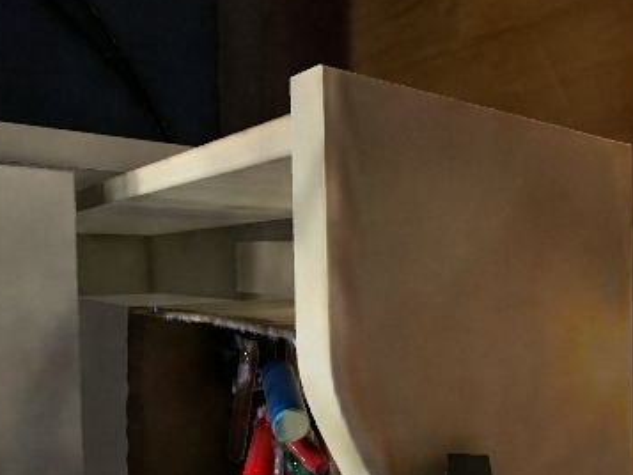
> camera to the blue cylinder located at (295, 424) distance pls
approximately 26.9 cm
> Between pixel (181, 50) and pixel (268, 234), what's closest to the camera?
pixel (268, 234)
> Distance of pixel (117, 316) from the lens?
approximately 47.8 cm
> Pixel (552, 61) vs pixel (385, 408): how much deeper into the scene is the first?
approximately 49.3 cm
> Which is more close to camera, pixel (140, 114) or pixel (390, 325)?
pixel (390, 325)
